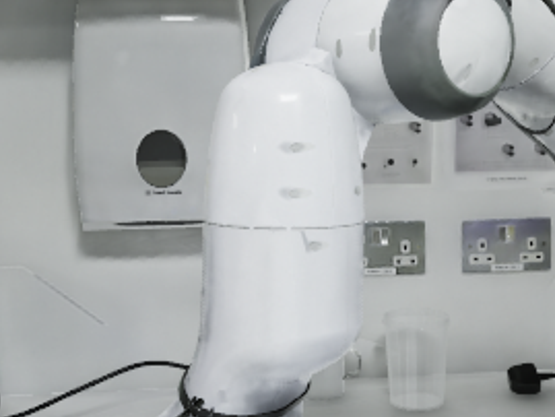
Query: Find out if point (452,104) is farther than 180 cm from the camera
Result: No
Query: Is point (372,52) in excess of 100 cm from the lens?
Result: No
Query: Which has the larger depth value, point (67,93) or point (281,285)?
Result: Point (67,93) is the farther one.
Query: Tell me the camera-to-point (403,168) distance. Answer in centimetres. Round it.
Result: The camera is 176 cm from point (403,168).
